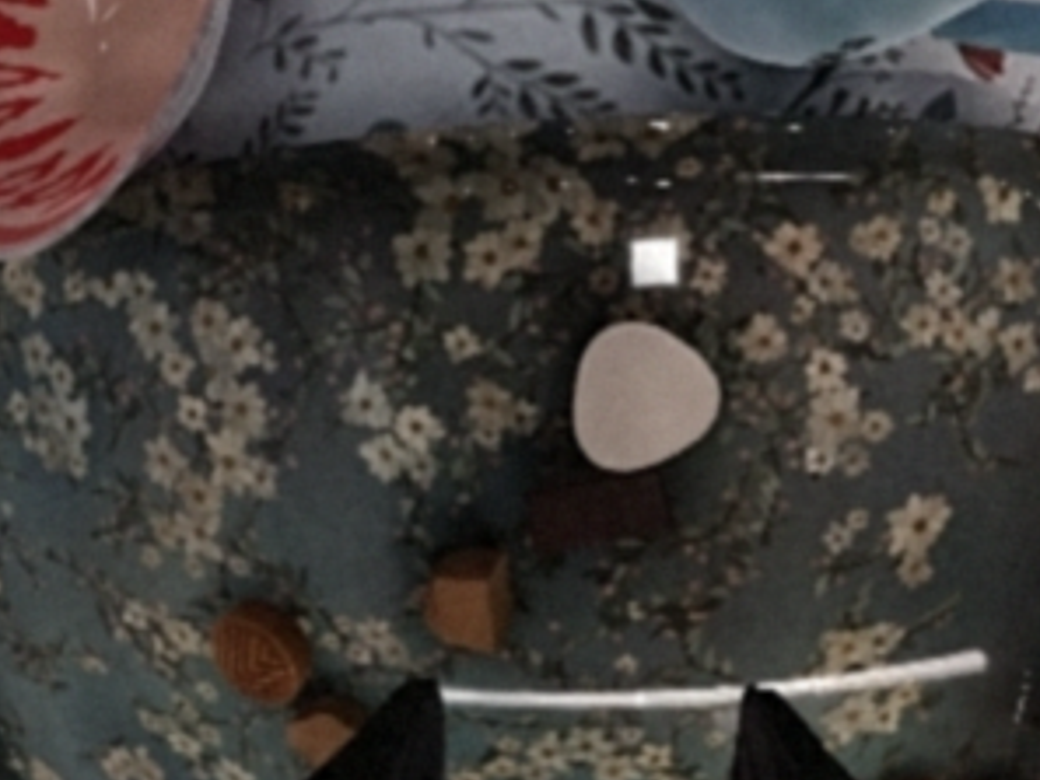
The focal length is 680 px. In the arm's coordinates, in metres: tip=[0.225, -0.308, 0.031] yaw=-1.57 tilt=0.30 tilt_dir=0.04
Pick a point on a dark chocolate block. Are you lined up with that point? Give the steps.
Dark chocolate block: pixel (618, 498)
Spot straight below the gripper: (598, 528)
Offset right in the image ~ 0.004 m
Offset up in the image ~ 0.015 m
Image right, in the arm's axes = (cos(yaw), sin(yaw)) = (cos(-1.57), sin(-1.57)) = (0.001, -1.000)
Image up, in the arm's axes = (-sin(yaw), cos(yaw)) = (1.000, 0.001)
Move = offset right * image right + offset up * image up = 0.004 * (0.001, -1.000) + 0.015 * (1.000, 0.001) = (0.015, -0.004) m
Target = tip + move = (0.225, -0.308) + (0.015, -0.004) = (0.240, -0.312) m
Distance to move = sqrt(0.015**2 + (-0.004)**2) = 0.016 m
Lined up (within 0.02 m)? 0.016 < 0.02, so yes
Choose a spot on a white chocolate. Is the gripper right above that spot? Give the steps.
White chocolate: pixel (632, 386)
Spot straight below the gripper: (598, 528)
Offset right in the image ~ 0.006 m
Offset up in the image ~ 0.040 m
Image right, in the arm's axes = (cos(yaw), sin(yaw)) = (cos(-1.57), sin(-1.57)) = (0.001, -1.000)
Image up, in the arm's axes = (-sin(yaw), cos(yaw)) = (1.000, 0.001)
Move = offset right * image right + offset up * image up = 0.006 * (0.001, -1.000) + 0.040 * (1.000, 0.001) = (0.040, -0.006) m
Target = tip + move = (0.225, -0.308) + (0.040, -0.006) = (0.265, -0.314) m
Distance to move = sqrt(0.040**2 + (-0.006)**2) = 0.040 m
Lined up (within 0.02 m)? 0.040 >= 0.02, so no
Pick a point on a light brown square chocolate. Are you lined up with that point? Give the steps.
Light brown square chocolate: pixel (470, 596)
Spot straight below the gripper: (598, 528)
Offset right in the image ~ -0.030 m
Offset up in the image ~ -0.012 m
Image right, in the arm's axes = (cos(yaw), sin(yaw)) = (cos(-1.57), sin(-1.57)) = (0.001, -1.000)
Image up, in the arm's axes = (-sin(yaw), cos(yaw)) = (1.000, 0.001)
Move = offset right * image right + offset up * image up = -0.030 * (0.001, -1.000) + (-0.012) * (1.000, 0.001) = (-0.012, 0.030) m
Target = tip + move = (0.225, -0.308) + (-0.012, 0.030) = (0.213, -0.278) m
Distance to move = sqrt((-0.012)**2 + 0.030**2) = 0.032 m
Lined up (within 0.02 m)? 0.032 >= 0.02, so no
